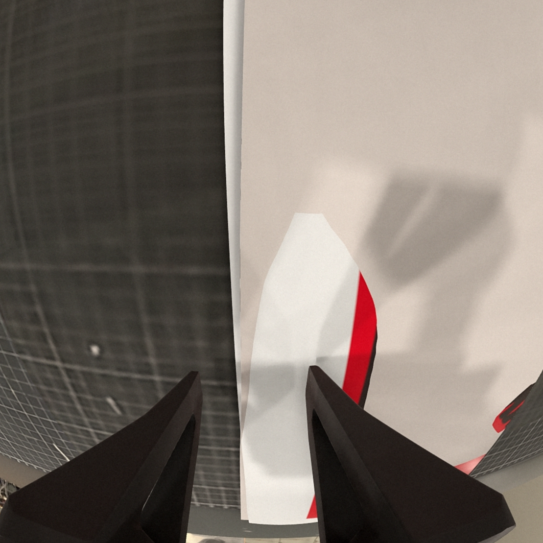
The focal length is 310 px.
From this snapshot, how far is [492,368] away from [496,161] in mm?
96

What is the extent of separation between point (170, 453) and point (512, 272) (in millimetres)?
129

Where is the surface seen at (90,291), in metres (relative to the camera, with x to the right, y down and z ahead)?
(-0.065, 0.007, 0.101)

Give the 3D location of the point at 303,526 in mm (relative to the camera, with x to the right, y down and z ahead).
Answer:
(29, 212, 201)

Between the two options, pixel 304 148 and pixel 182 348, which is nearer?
pixel 304 148

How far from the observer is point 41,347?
0.113 metres

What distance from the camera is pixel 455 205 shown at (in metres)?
0.086

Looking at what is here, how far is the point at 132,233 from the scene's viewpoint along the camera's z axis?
92 mm

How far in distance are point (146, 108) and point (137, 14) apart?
0.101ft

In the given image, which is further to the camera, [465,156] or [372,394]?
[372,394]

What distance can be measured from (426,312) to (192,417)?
88 mm

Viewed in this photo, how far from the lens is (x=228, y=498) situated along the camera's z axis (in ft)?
0.552

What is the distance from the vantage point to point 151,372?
0.117 metres

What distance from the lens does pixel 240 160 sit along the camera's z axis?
3.25 inches

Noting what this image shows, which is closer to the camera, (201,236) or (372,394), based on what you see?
(201,236)

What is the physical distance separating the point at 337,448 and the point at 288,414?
0.061 meters

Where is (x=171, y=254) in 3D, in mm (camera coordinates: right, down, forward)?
(-32, -5, 96)

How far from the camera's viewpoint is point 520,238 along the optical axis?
9.1 centimetres

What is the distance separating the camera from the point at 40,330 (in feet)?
0.356

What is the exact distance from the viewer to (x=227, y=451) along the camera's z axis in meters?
0.142

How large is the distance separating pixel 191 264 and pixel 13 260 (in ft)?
0.249
